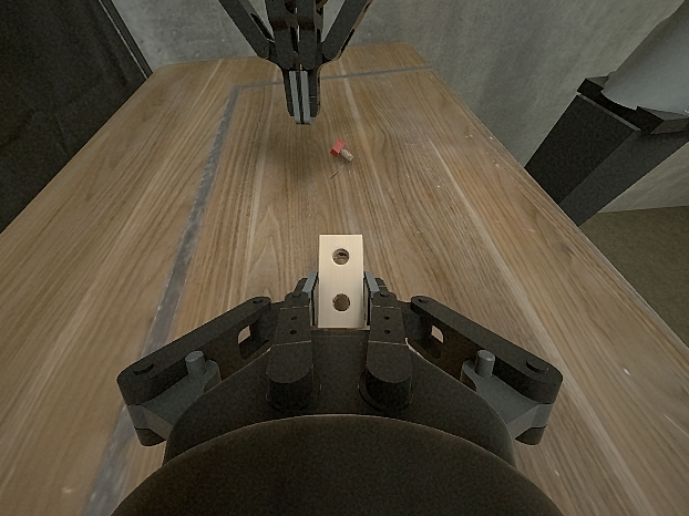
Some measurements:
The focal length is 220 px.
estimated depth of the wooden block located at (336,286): 14 cm.
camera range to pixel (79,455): 16 cm.
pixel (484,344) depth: 8 cm.
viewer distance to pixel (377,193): 31 cm.
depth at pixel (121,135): 43 cm.
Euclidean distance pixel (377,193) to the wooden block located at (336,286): 21 cm.
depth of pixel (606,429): 16 cm.
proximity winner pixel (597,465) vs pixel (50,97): Pixel (597,465).
